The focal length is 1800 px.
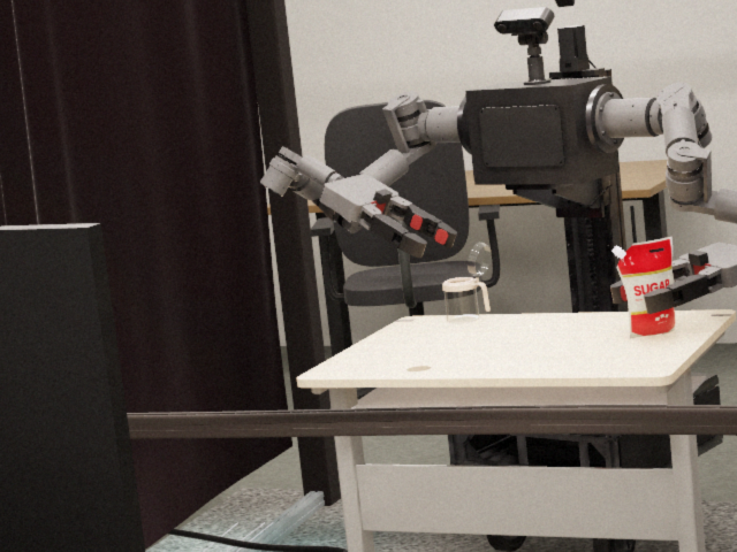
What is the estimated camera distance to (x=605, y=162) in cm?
444.5

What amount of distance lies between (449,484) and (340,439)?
10.21 inches

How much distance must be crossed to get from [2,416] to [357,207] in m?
2.202

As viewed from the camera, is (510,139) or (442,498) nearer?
(442,498)

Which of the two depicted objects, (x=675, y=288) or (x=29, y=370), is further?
(x=675, y=288)

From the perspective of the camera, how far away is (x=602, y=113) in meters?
4.338

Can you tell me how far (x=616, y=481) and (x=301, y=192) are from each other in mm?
1238

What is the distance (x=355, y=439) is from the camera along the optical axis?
390.6cm

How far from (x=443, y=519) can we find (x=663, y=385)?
63.3 centimetres

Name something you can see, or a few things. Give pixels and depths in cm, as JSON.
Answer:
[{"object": "clear glass jar", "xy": [455, 292], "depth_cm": 411.6}]

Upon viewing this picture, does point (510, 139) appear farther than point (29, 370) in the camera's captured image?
Yes

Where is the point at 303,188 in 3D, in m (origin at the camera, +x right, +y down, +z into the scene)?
(-0.162, -0.219, 4.480)

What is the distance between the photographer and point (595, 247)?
471.8cm

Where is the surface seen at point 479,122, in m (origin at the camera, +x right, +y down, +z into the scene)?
(0.278, -0.385, 4.513)

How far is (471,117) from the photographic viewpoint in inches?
178.17

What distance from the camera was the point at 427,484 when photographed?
384.5cm

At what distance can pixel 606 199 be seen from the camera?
4605mm

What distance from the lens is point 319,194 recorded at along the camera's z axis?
4.562 meters
